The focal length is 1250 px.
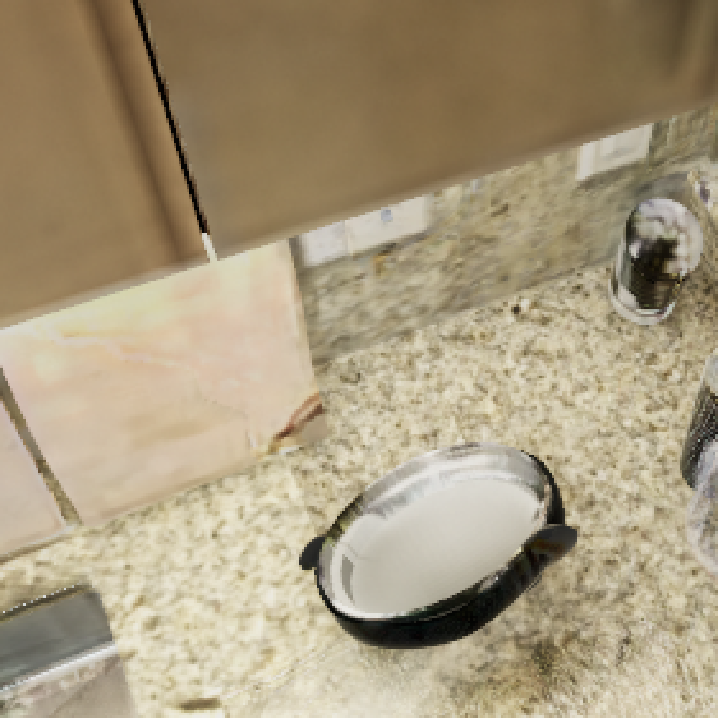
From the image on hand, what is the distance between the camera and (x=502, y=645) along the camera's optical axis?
1080 mm

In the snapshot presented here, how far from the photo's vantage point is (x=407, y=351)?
49.39 inches

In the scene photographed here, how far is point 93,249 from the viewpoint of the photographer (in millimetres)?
562

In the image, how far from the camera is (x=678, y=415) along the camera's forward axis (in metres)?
1.192

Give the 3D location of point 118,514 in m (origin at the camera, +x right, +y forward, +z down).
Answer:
(-0.215, 1.172, 0.143)

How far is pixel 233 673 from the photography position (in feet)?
3.566

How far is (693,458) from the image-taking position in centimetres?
110.2

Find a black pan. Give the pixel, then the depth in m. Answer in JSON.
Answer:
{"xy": [466, 509], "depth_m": 1.097}

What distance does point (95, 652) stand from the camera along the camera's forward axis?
49.69 inches

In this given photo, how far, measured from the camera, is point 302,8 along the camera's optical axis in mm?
495

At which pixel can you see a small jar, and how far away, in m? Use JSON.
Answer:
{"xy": [637, 267], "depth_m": 1.152}
